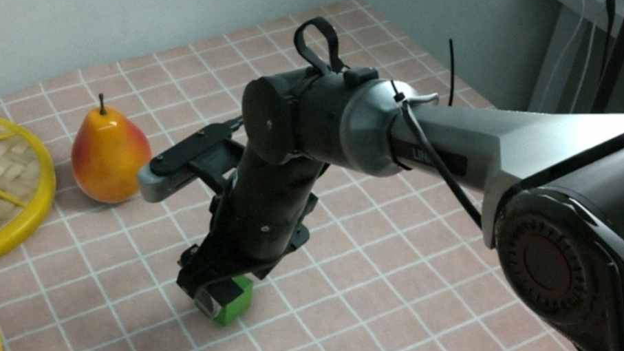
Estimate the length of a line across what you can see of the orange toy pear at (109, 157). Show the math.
Actual size ≈ 8.4 cm
Edge pixels: (90, 197), (129, 119)
Size in the image = sqrt((129 - 90)^2 + (197 - 119)^2) = 87 px
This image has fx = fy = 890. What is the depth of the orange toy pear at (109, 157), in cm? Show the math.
Depth = focal length * actual size / size in the image = 890 * 8.4 / 87 = 85.9 cm
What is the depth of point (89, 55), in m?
1.025
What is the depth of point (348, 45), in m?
1.082
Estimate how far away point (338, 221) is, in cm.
86.5
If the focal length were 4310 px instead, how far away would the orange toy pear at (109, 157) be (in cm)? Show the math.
Depth = focal length * actual size / size in the image = 4310 * 8.4 / 87 = 416.1 cm
